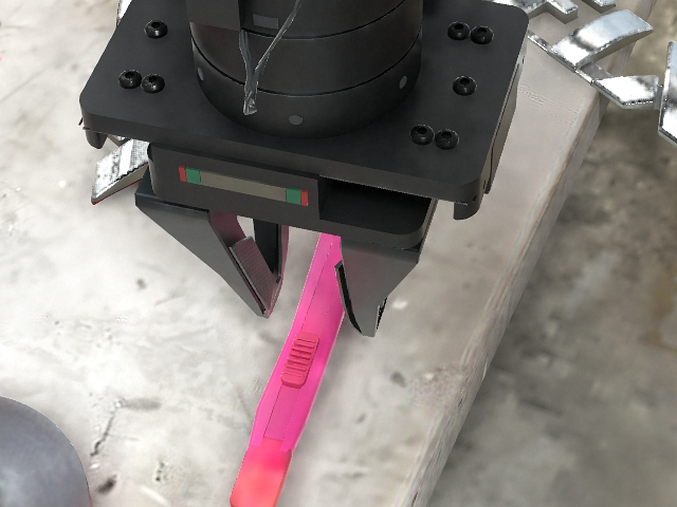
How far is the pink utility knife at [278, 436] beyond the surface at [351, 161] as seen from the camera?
Close to 9.6 cm.

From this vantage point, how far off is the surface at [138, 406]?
51.3 cm from the camera.

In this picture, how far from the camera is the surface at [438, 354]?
Close to 52.3 cm.

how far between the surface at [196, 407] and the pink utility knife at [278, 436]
Looks like 3.0 cm.

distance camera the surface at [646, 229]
59.9 cm, roughly.

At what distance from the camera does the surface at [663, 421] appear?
The depth is 55.0 cm.

